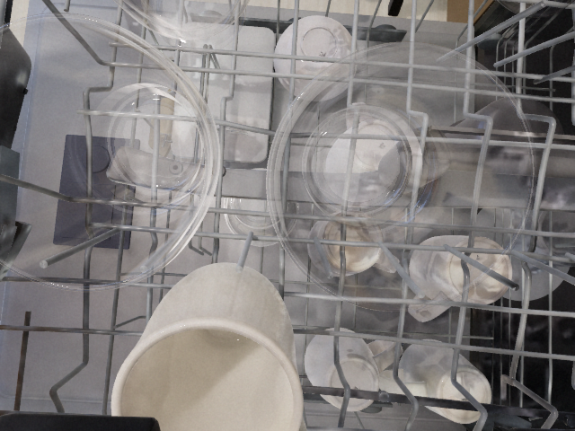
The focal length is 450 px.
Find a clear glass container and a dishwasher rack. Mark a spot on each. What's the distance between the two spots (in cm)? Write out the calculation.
Clear glass container: pixel (412, 185), depth ≈ 23.9 cm
Dishwasher rack: pixel (550, 166), depth ≈ 27.7 cm
Gap across the image ≈ 9.6 cm
Depth gap = 27.7 − 23.9 = 3.8 cm
Straight-line distance = √(gap across the image² + depth gap²) = √(9.6² + 3.8²) = 10.3 cm
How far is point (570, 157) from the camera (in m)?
0.277
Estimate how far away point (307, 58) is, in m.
0.297
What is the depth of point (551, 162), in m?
0.276
